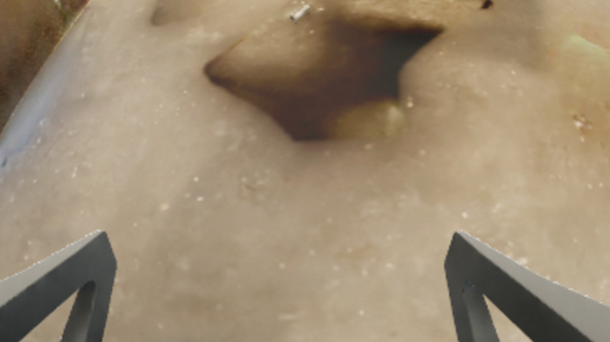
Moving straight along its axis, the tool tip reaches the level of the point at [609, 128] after 9.4 inches.
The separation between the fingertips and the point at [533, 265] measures 12.4 inches.
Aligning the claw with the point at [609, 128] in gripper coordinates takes 14.4 inches right and 3.0 inches down.
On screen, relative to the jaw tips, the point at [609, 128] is higher.
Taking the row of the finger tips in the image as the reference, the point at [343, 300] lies below it.
